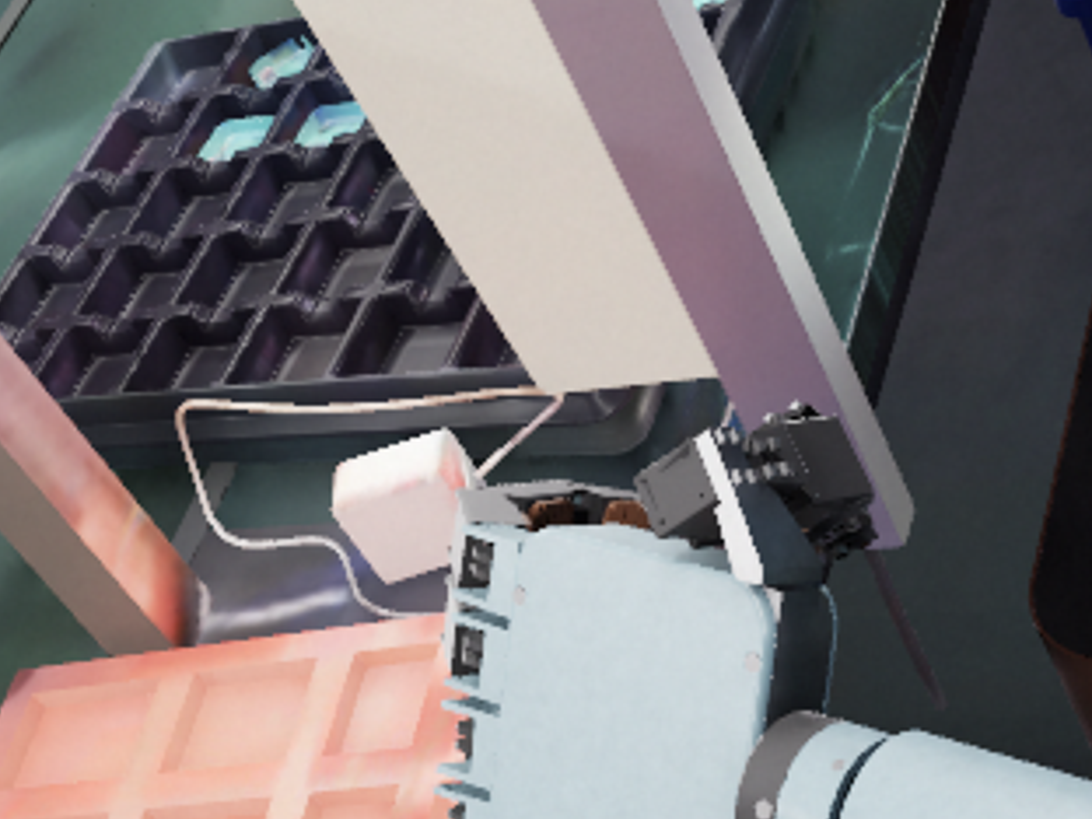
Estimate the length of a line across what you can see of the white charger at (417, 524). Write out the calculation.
Real size ≈ 5.7 cm
Edge pixels: (392, 448), (432, 569)
Apparent size = √((432 - 392)² + (569 - 448)²) = 127 px
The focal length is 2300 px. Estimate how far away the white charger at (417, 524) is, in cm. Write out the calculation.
Distance = focal length × real size / apparent size = 2300 × 5.7 / 127 = 103.2 cm
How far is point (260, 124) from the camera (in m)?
1.276
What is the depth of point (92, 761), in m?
1.010
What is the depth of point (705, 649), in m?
0.581
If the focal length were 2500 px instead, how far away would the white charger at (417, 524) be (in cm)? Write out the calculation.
Distance = focal length × real size / apparent size = 2500 × 5.7 / 127 = 112.2 cm
